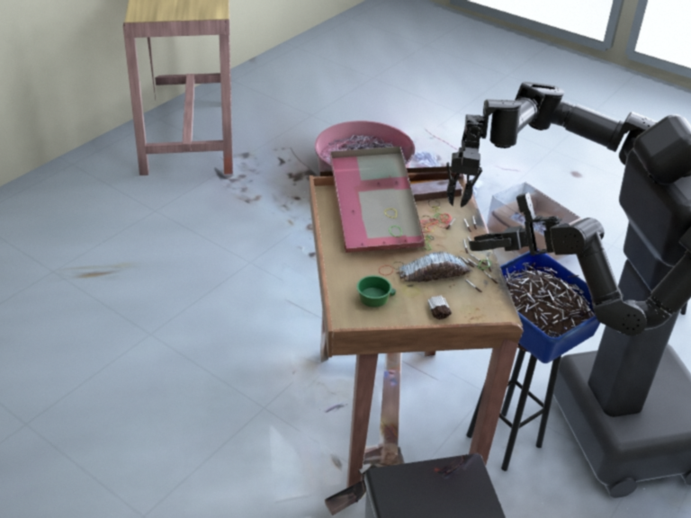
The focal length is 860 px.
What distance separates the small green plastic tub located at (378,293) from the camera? 2.49 meters.
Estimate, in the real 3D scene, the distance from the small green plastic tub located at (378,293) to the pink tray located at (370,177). 0.52 meters.
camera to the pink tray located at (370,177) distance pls 2.86 meters.
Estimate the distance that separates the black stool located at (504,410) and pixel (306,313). 0.91 meters.
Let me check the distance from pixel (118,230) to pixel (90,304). 0.51 meters.
